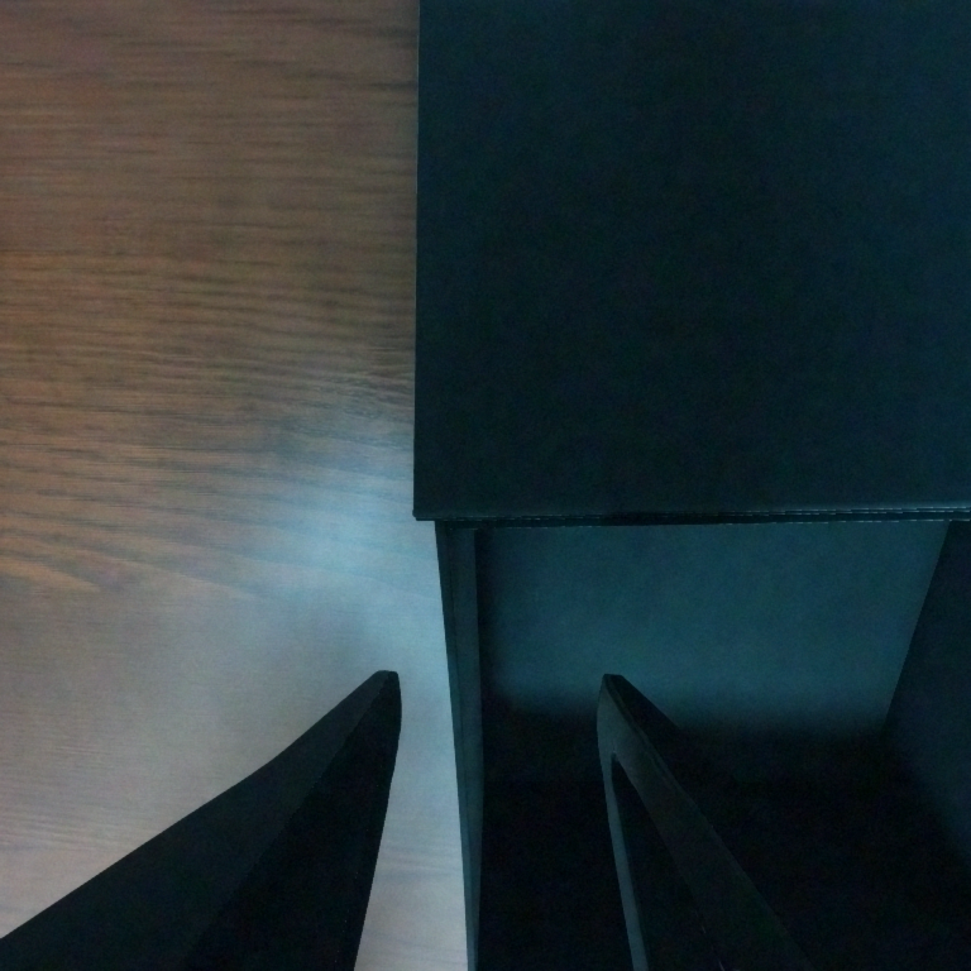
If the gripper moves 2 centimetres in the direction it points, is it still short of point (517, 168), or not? yes
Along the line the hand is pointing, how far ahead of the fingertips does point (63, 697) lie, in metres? 0.088 metres
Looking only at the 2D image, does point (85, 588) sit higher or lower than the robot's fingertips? higher
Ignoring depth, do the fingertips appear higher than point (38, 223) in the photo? no
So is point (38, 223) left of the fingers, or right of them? left
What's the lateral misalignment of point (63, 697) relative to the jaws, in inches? left 8.8 inches
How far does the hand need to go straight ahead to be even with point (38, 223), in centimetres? 9.3 centimetres
